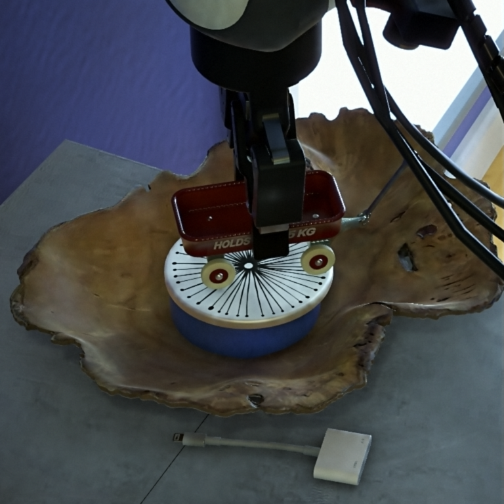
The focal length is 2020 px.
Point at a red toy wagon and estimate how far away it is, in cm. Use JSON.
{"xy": [219, 212], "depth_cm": 122.8}
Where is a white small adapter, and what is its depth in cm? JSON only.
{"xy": [339, 455], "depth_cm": 117.1}
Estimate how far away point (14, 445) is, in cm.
119.5
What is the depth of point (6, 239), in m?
1.34
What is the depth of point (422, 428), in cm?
120.0
